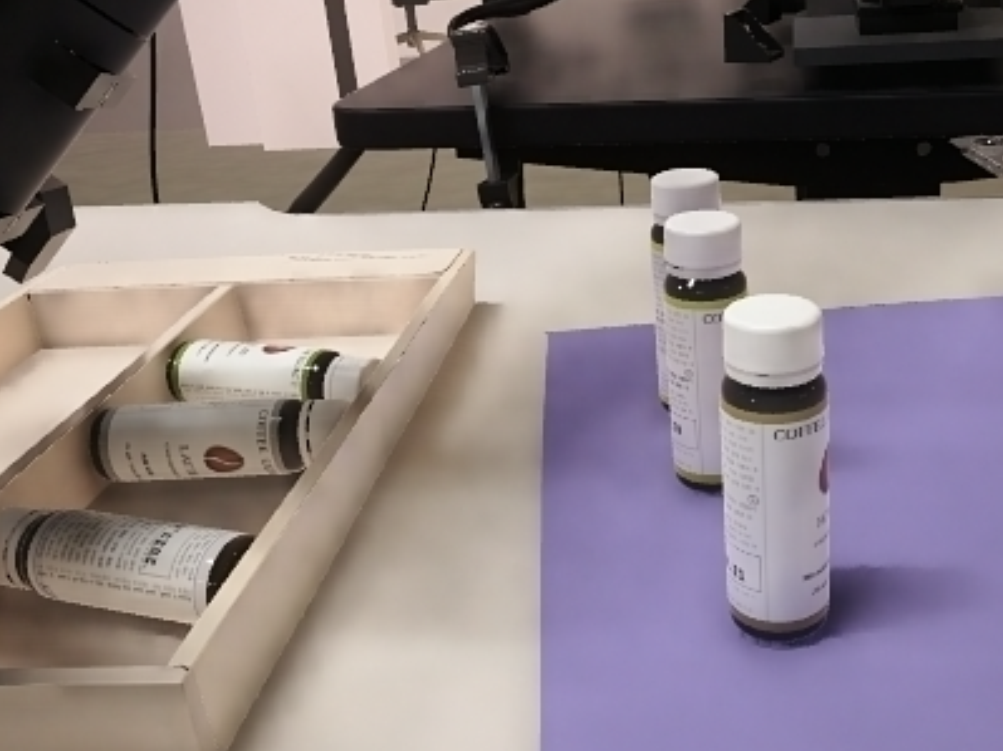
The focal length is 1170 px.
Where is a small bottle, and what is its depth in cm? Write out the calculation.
Location: (767, 566)
Opposite edges: (724, 509), (828, 506)
Apparent size = √((828 − 724)² + (509 − 506)²) = 104 px
True size ≈ 2.3 cm
Depth = focal length × true size ÷ apparent size = 1170 × 2.3 ÷ 104 = 25.9 cm
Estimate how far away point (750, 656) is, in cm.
26.6
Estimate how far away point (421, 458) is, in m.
0.374
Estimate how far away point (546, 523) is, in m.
0.326
